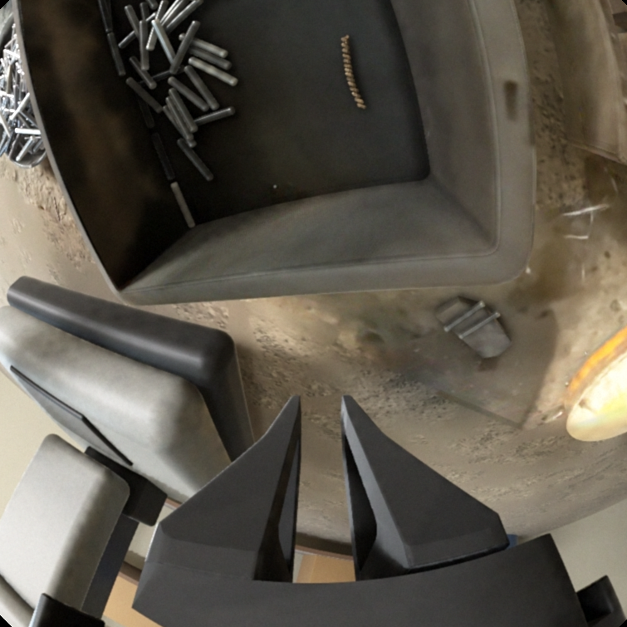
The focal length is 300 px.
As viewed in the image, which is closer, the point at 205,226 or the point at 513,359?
the point at 205,226

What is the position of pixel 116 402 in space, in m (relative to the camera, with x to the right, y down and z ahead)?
(-0.196, 0.088, 0.247)

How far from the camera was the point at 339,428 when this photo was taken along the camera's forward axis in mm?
535

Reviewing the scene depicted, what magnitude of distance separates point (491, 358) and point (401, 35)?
1.210 ft

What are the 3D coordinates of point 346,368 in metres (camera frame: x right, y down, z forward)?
(0.046, 0.076, 0.414)

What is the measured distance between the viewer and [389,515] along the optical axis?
4.4 centimetres

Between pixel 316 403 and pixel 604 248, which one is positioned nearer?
pixel 604 248

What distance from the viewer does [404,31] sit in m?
0.141

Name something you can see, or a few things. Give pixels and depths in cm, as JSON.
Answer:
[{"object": "small tan spring", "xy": [349, 67], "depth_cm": 17.5}, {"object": "metal pin", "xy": [207, 68], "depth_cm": 18.8}]

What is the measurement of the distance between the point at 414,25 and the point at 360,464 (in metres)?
0.232

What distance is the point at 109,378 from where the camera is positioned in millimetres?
261

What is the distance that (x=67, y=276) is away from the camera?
1.447ft

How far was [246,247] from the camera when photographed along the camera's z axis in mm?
209

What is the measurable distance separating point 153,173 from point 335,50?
0.673ft

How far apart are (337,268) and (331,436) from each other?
0.482 meters

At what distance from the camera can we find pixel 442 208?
0.580 ft

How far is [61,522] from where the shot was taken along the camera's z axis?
0.790 ft

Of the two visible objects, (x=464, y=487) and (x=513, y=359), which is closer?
(x=513, y=359)
